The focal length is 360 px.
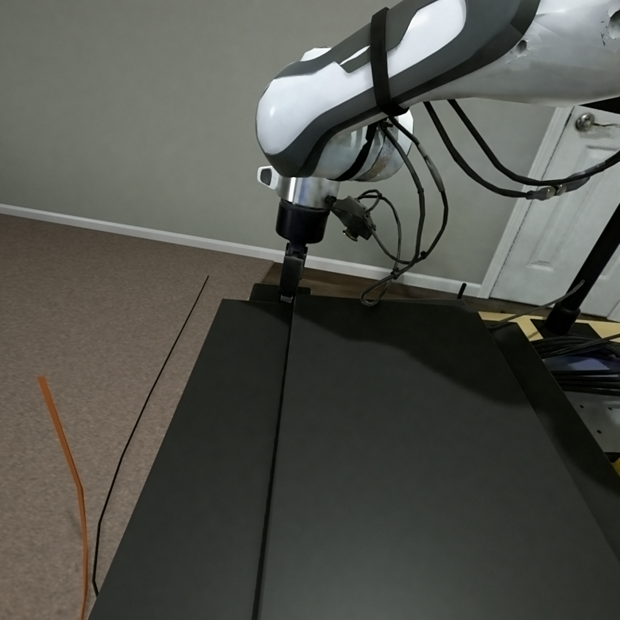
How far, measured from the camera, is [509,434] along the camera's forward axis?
33.1cm

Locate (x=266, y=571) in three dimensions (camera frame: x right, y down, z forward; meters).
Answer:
(-0.028, 0.172, 0.233)

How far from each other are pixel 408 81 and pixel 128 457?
130.1 centimetres

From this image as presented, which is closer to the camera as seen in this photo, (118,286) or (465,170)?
(465,170)

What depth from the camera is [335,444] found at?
0.310m

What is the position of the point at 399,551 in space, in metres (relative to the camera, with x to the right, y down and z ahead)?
(0.063, 0.169, 0.248)

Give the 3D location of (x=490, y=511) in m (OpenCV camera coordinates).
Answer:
(0.139, 0.155, 0.274)

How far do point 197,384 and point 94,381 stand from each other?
126.5 cm

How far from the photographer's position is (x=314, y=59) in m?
0.304

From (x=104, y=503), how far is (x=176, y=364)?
1.858 ft

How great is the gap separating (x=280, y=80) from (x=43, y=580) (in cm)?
124.2

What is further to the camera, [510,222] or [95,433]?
[510,222]

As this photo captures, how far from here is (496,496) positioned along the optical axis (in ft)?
0.931

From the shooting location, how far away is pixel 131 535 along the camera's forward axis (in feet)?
0.881

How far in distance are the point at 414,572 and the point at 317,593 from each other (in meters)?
0.067

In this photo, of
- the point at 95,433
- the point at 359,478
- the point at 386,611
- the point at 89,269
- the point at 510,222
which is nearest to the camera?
the point at 386,611

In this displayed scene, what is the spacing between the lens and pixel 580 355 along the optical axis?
592 millimetres

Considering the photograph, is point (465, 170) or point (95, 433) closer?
point (465, 170)

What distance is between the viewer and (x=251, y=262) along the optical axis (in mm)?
2185

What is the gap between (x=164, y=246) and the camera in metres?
2.286

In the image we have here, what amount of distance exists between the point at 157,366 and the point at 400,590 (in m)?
1.432

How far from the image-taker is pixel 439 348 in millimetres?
420

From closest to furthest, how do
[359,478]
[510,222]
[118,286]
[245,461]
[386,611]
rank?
[386,611] < [359,478] < [245,461] < [510,222] < [118,286]
